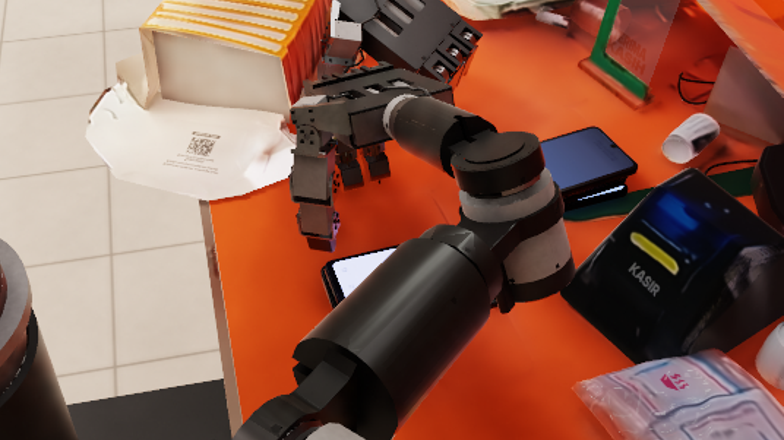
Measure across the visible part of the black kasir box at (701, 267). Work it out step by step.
Physical size ≈ 18.1 cm
Opposite edges: (623, 353), (753, 212)
Size in the image = √((753 - 623)² + (353 - 212)²) = 192 px
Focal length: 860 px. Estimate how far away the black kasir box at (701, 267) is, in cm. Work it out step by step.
Distance from the camera = focal length · physical size / size in the image = 860 · 18.1 / 192 = 81.1 cm
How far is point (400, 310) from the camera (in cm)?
47.8
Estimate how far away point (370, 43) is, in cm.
95.8
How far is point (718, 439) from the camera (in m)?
0.69
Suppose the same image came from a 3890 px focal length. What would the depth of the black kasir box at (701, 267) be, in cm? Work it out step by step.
Distance from the camera = focal length · physical size / size in the image = 3890 · 18.1 / 192 = 366.7 cm
